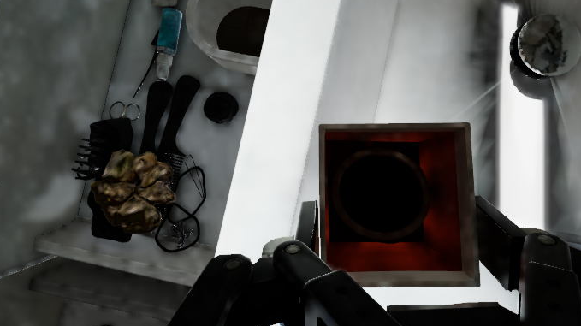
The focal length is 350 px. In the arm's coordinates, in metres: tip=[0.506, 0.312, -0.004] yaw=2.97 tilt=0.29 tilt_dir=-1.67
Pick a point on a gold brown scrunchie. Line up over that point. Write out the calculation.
Gold brown scrunchie: at (134, 207)
Spot straight below the gripper: (379, 201)
Gap right in the image ~ -0.286 m
Gap up in the image ~ -0.035 m
Image right, in the arm's axes = (cos(yaw), sin(yaw)) = (cos(2.97), sin(2.97)) = (-0.985, 0.171)
Image up, in the arm's axes = (-sin(yaw), cos(yaw)) = (-0.171, -0.985)
Move = gap right * image right + gap up * image up = -0.286 * (-0.985, 0.171) + (-0.035) * (-0.171, -0.985) = (0.288, -0.014) m
Goal = tip + move = (0.506, 0.312) + (0.288, -0.014) = (0.794, 0.298) m
Length of the move = sqrt(0.288**2 + (-0.014)**2) = 0.288 m
Lined up to begin with (within 0.02 m)? 0.288 >= 0.02, so no
